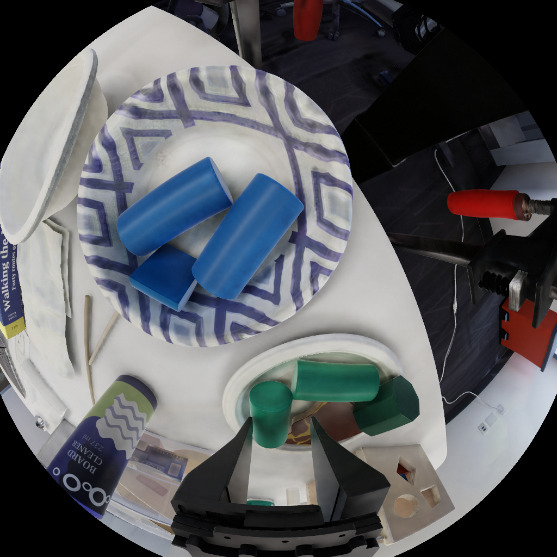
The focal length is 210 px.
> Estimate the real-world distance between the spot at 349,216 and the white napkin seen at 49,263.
About 26 cm.
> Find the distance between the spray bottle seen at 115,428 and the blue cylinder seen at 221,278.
approx 15 cm
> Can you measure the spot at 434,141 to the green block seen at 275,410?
It comes to 25 cm.
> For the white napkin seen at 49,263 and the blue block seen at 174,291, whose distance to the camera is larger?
The white napkin is farther.
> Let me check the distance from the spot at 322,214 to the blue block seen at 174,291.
Estimated: 8 cm.
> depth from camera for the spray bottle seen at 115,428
Estimated at 9 cm.
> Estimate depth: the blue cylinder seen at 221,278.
9 cm.
